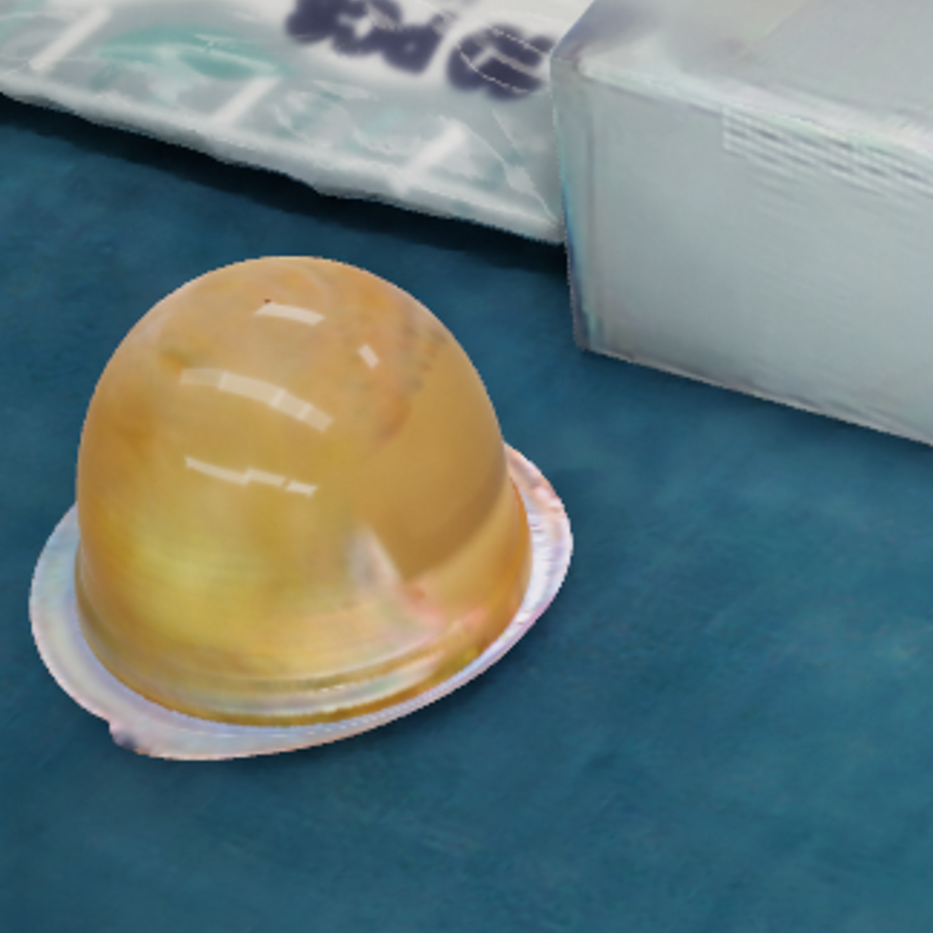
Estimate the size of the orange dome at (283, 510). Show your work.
Actual size: about 8.7 cm
Opposite edges: (46, 662), (482, 383)
Size in the image = sqrt((482 - 46)^2 + (662 - 383)^2) = 518 px
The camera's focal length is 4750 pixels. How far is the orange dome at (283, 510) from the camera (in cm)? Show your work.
Depth = focal length * actual size / size in the image = 4750 * 8.7 / 518 = 79.8 cm
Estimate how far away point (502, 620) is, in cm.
78.7
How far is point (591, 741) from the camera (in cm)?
77.0
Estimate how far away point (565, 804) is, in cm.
75.8
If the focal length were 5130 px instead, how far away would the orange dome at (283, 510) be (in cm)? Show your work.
Depth = focal length * actual size / size in the image = 5130 * 8.7 / 518 = 86.2 cm
